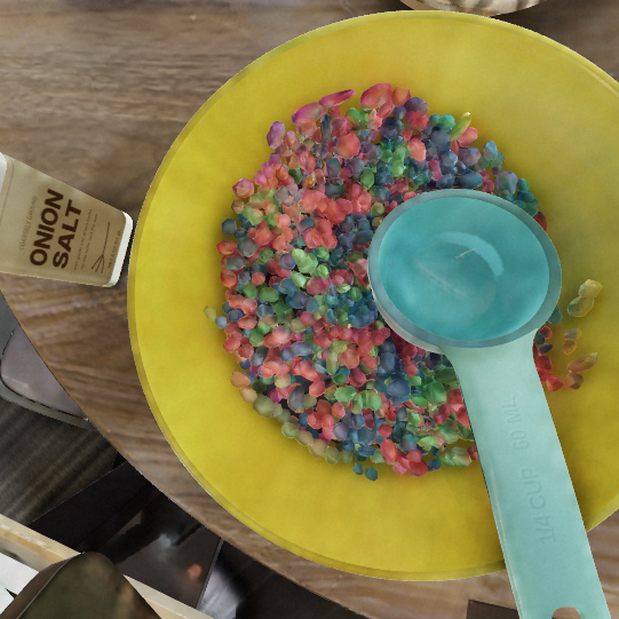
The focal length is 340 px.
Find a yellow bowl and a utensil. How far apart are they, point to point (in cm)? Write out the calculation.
Yellow bowl: at (288, 498), depth: about 12.1 cm
Utensil: at (444, 301), depth: about 14.5 cm
Gap across the image: about 9.6 cm
Depth gap = 14.5 - 12.1 = 2.4 cm
Straight-line distance = sqrt(gap across the image^2 + depth gap^2) = sqrt(9.6^2 + 2.4^2) = 9.9 cm
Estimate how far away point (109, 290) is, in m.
0.192
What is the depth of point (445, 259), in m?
0.148
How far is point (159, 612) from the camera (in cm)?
48.8
